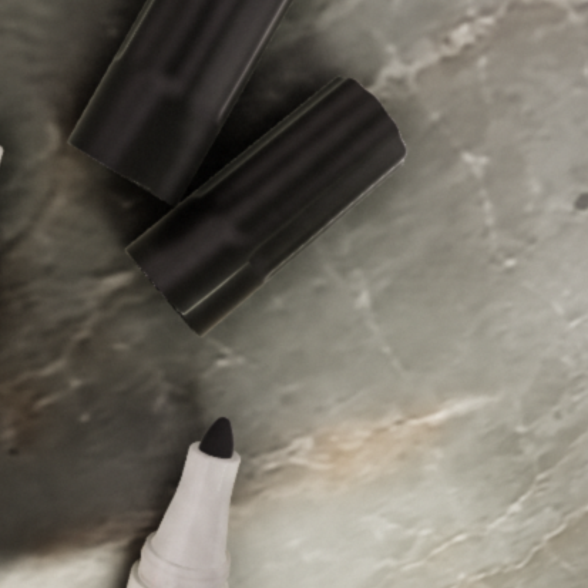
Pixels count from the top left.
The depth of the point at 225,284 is 4 inches.
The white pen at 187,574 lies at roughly 4 inches from the camera.
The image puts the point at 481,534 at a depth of 5 inches.
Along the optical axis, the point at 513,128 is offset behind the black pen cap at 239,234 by 1 inch.
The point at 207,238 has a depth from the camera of 4 inches.
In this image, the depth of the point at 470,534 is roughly 5 inches.
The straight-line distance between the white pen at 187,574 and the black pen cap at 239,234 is 2 inches.
